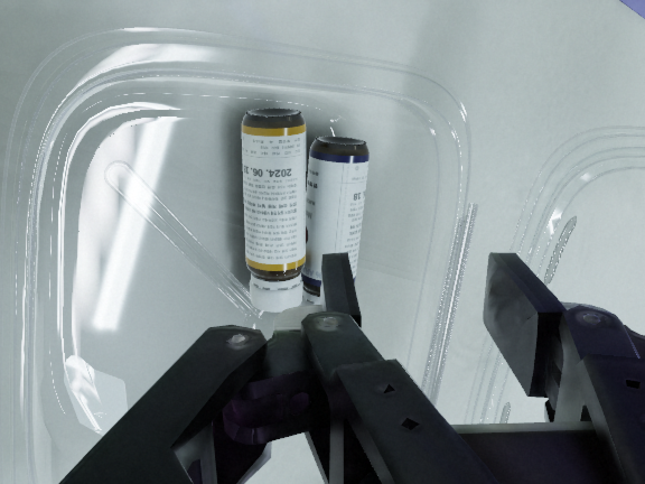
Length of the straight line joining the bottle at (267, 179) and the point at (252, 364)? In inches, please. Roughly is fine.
Roughly 5 in in a straight line.
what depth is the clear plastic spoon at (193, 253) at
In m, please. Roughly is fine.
Around 0.24 m.
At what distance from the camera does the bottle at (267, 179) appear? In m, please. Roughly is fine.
Roughly 0.22 m from the viewpoint.
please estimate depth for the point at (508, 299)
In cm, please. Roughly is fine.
About 15 cm from the camera.
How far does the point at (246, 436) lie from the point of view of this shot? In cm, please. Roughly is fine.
I'd say 12 cm.
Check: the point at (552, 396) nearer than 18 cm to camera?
Yes
